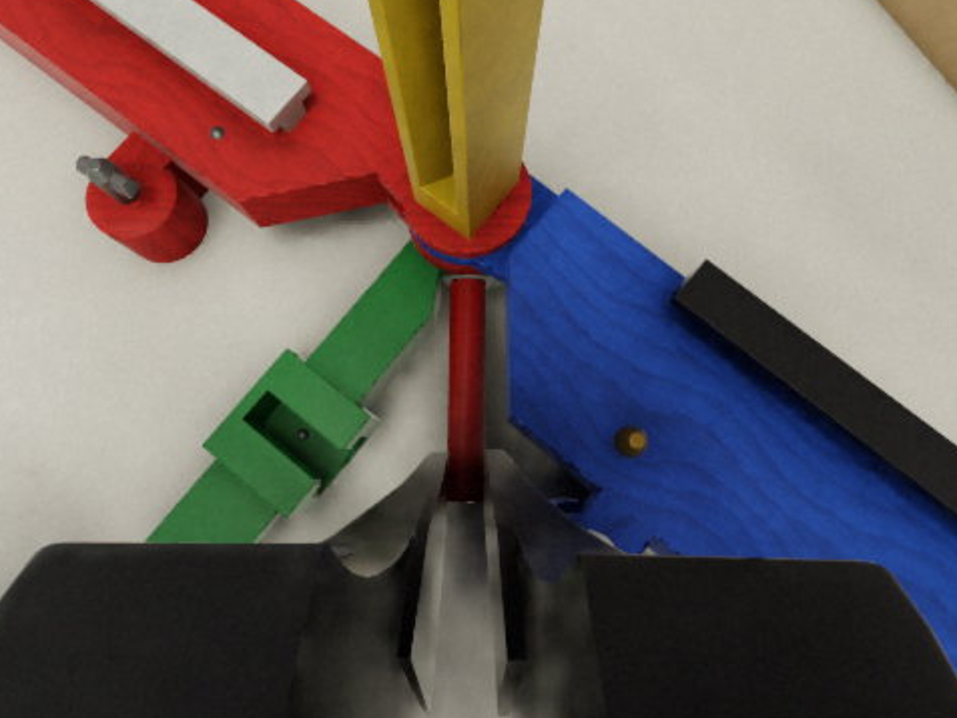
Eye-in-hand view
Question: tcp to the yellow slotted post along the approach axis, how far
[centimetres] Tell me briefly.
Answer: I'd say 1.8 centimeters.

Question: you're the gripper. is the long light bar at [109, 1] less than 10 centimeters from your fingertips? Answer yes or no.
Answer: No

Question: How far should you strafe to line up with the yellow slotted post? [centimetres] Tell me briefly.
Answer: Approximately 0.5 centimeters to the left.

